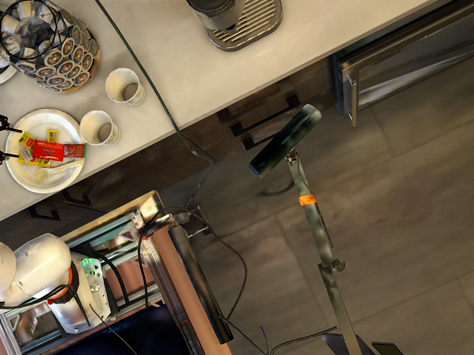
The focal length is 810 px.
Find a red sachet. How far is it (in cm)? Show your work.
Pixel: (49, 148)
Opposite edges: (33, 148), (63, 153)
Size in pixels = √((63 - 33)² + (153 - 148)²) = 30 px
Real size ≈ 8.2 cm
Depth = focal length · real size / size in pixels = 810 · 8.2 / 30 = 221.4 cm
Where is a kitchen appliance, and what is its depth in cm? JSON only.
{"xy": [395, 61], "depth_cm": 225.0}
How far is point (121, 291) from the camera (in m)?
2.204
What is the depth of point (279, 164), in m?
2.915
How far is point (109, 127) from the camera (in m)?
2.149
